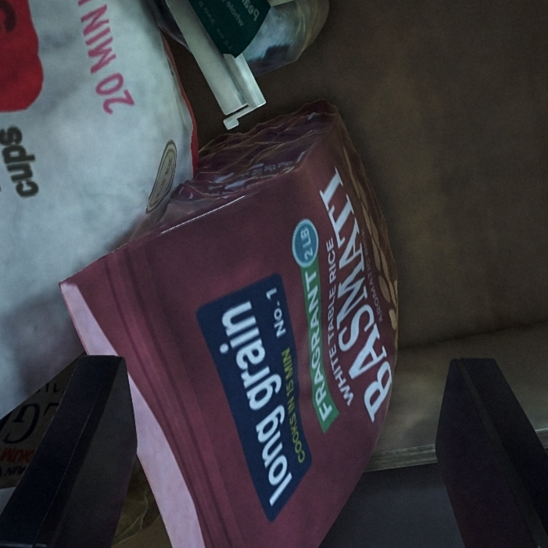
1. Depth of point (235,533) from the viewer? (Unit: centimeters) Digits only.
18.8
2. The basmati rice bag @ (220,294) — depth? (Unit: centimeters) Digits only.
17.9
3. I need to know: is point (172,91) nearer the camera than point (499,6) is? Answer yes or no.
Yes
